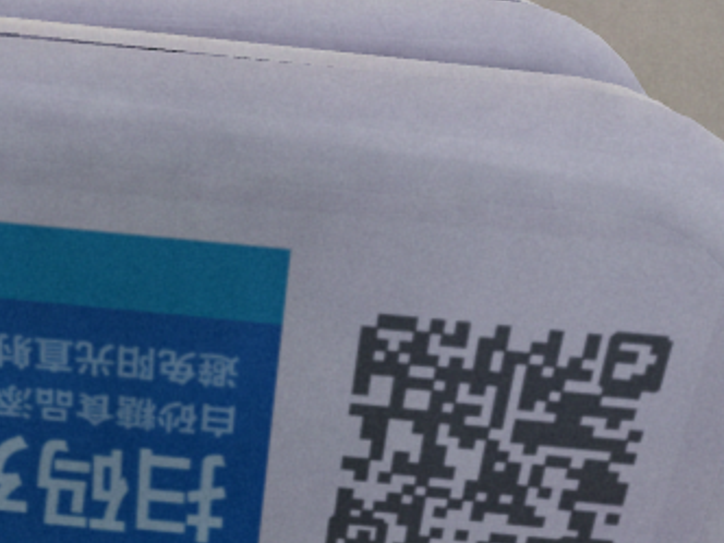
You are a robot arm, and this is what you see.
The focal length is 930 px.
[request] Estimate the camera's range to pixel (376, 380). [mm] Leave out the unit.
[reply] 48
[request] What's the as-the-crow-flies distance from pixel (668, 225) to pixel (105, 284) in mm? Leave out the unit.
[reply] 27
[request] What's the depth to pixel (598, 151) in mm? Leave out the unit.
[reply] 45
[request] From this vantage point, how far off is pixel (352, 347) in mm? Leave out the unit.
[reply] 47
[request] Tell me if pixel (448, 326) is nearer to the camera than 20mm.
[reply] No
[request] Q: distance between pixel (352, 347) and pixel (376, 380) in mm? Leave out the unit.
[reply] 2
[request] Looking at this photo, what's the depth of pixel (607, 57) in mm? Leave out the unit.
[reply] 61
